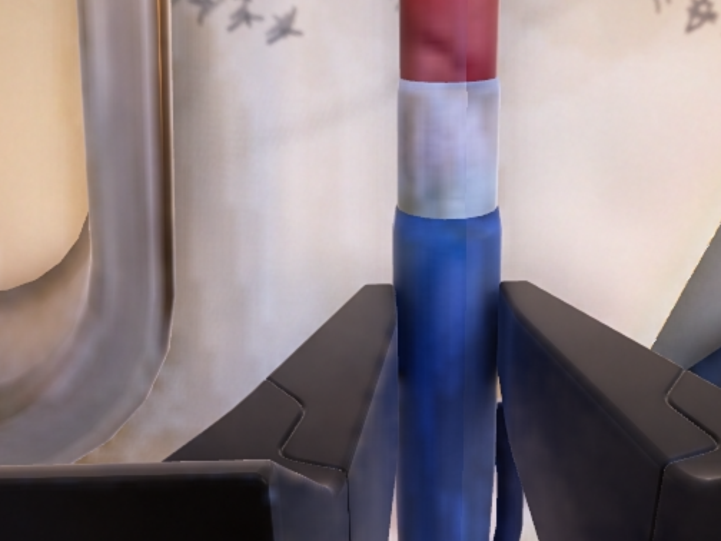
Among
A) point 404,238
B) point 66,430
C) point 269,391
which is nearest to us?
point 269,391

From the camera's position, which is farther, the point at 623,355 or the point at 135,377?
the point at 135,377

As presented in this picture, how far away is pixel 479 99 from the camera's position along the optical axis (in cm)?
9.5

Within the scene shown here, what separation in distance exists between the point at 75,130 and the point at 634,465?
0.364 ft

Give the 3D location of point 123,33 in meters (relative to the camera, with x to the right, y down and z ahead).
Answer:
(-0.030, -0.030, 0.104)

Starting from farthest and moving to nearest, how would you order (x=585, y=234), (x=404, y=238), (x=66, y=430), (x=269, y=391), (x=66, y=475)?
1. (x=585, y=234)
2. (x=66, y=430)
3. (x=404, y=238)
4. (x=269, y=391)
5. (x=66, y=475)

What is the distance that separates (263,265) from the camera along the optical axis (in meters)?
0.149

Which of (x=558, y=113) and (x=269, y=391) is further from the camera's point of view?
(x=558, y=113)

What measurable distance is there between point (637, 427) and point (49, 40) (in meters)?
0.114

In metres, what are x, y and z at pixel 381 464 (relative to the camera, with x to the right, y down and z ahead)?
(0.002, 0.020, 0.083)

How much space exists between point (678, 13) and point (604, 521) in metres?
0.094

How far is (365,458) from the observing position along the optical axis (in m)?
0.071

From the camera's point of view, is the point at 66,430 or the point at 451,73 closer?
the point at 451,73

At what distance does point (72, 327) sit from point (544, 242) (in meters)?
0.081

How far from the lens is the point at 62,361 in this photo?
0.403 feet

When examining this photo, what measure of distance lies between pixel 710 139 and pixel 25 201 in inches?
4.73

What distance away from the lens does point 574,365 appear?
7.8cm

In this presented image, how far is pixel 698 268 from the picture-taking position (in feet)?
0.509

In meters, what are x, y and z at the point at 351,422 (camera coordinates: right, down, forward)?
(-0.001, 0.013, 0.068)

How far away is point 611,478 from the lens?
70mm

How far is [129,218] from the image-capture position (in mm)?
112

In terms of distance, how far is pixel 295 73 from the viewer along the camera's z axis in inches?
5.40
